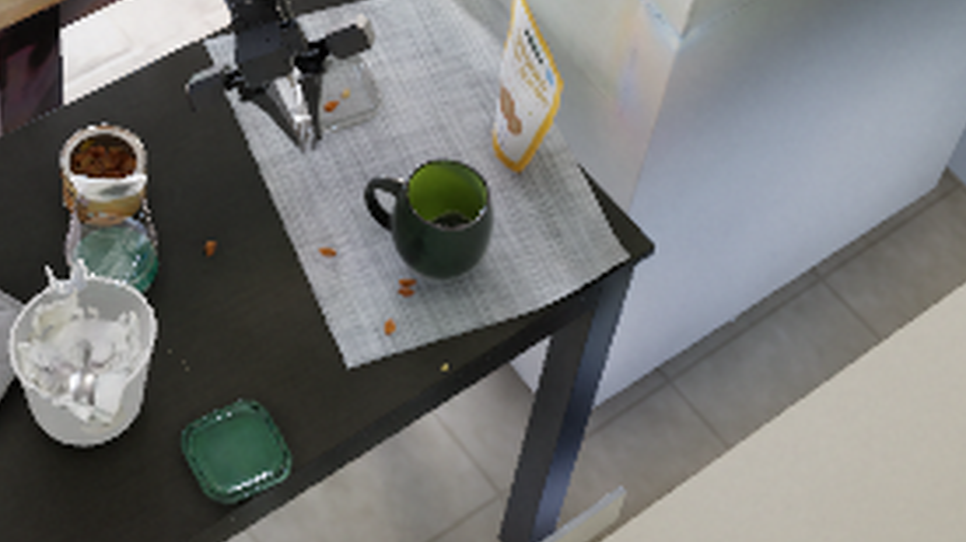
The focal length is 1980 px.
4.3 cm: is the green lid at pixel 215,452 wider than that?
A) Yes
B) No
A
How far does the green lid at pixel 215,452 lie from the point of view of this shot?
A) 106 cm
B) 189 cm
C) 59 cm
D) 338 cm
B
